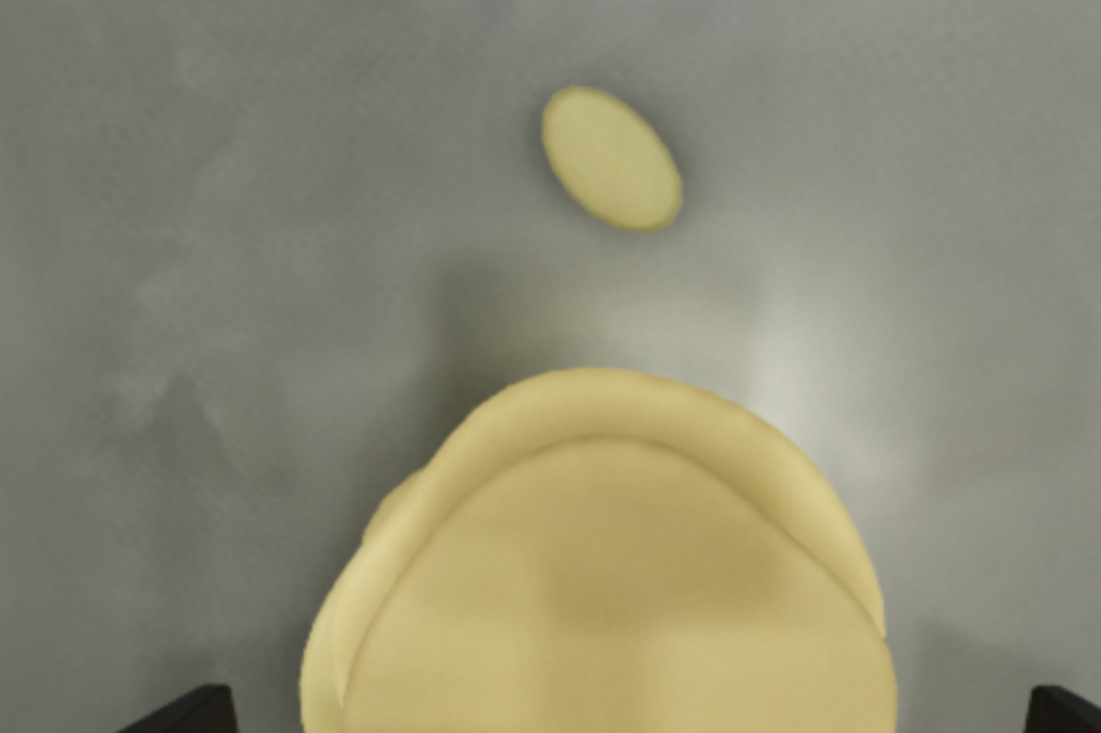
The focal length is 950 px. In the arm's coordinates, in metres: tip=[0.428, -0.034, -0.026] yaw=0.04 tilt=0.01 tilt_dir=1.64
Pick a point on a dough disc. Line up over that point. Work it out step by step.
Dough disc: pixel (556, 639)
Spot straight below the gripper: (630, 681)
Gap right in the image ≈ -0.009 m
Gap up in the image ≈ 0.006 m
Image right, in the arm's axes = (cos(yaw), sin(yaw)) = (cos(0.04), sin(0.04)) = (0.999, 0.040)
Image up, in the arm's axes = (-sin(yaw), cos(yaw)) = (-0.040, 0.999)
Move = gap right · image right + gap up · image up = -0.009 · (0.999, 0.040) + 0.006 · (-0.040, 0.999) = (-0.009, 0.006) m
New position = tip + move = (0.428, -0.034) + (-0.009, 0.006) = (0.419, -0.028) m
Distance to move = √((-0.009)² + 0.006²) = 0.011 m
Lined up before the move (within 0.02 m)? 0.011 < 0.02, so yes
